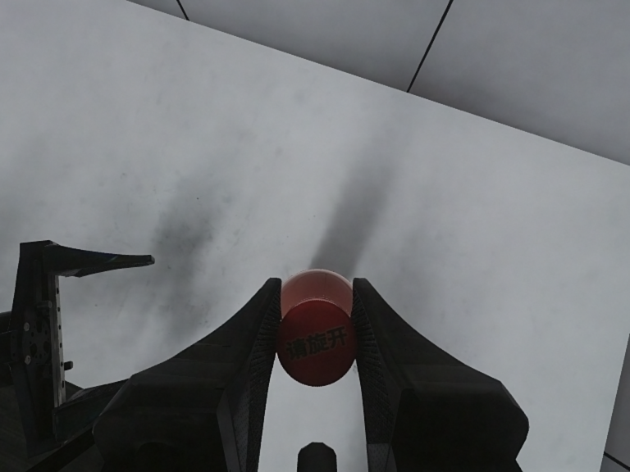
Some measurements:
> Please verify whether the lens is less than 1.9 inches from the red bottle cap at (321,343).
no
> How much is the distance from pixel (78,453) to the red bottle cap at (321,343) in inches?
37.8
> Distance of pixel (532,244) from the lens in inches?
15.0
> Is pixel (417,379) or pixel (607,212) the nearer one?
pixel (417,379)
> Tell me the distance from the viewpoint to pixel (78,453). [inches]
26.0
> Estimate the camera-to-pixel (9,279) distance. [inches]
15.4
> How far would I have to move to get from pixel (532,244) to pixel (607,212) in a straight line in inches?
4.8
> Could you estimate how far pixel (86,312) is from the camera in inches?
15.1
